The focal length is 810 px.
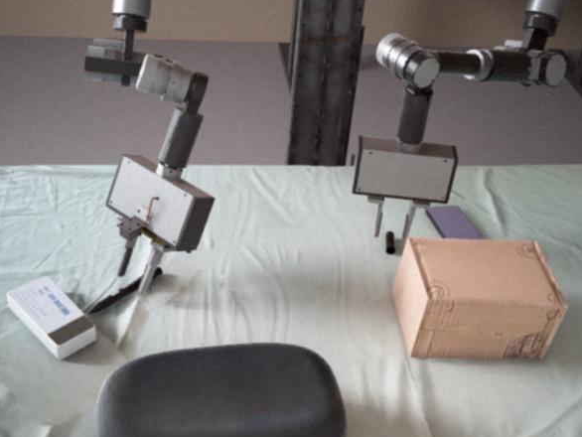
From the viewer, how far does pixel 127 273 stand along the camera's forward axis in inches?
49.44

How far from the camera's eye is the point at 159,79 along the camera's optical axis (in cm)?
109.7

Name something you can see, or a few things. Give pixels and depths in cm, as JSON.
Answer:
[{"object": "white rectangular block", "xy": [46, 302], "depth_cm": 115.1}, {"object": "black marker pen", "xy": [123, 294], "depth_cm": 120.0}, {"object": "brown cardboard box", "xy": [488, 294], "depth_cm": 112.1}]

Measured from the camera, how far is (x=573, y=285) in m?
1.32

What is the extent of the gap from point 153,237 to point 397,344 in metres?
0.38

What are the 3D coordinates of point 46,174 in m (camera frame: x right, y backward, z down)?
(-0.437, -1.453, -0.079)

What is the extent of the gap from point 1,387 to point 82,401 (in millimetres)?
109

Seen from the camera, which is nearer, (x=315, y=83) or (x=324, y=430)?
(x=324, y=430)

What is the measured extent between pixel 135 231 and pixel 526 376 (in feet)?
1.94

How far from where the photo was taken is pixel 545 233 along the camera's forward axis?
4.688ft

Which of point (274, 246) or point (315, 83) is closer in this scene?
point (274, 246)

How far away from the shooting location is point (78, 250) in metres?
1.29

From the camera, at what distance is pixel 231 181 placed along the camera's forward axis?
1.48 meters

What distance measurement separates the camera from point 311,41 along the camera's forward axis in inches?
71.75

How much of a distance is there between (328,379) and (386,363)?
7.48 inches

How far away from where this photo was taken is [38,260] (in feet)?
4.15

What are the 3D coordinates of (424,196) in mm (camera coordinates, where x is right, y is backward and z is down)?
(210, -1275, -35)

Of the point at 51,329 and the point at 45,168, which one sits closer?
the point at 51,329
